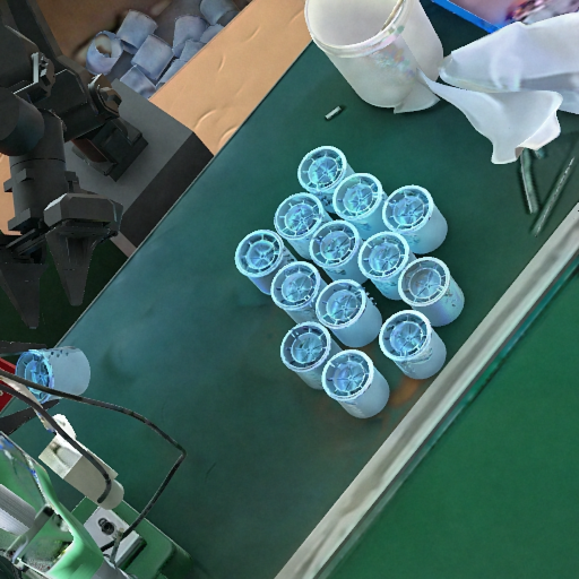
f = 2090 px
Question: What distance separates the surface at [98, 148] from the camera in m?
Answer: 2.33 metres.

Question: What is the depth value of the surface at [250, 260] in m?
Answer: 2.21 metres.

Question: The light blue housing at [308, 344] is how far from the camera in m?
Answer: 2.14 metres.

